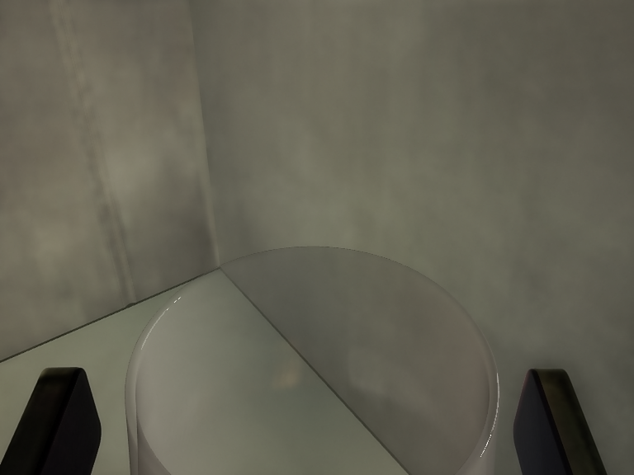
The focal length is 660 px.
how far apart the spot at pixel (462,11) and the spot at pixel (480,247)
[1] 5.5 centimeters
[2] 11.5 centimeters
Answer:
1
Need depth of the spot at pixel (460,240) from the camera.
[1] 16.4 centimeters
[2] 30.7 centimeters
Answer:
1
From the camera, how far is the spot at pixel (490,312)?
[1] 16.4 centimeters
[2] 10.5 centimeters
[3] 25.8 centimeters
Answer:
1
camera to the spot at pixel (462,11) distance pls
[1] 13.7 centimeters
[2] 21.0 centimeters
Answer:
1
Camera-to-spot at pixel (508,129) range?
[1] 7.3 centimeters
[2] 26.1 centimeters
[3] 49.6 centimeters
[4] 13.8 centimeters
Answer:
4
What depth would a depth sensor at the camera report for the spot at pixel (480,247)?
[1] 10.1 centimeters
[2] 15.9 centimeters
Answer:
2
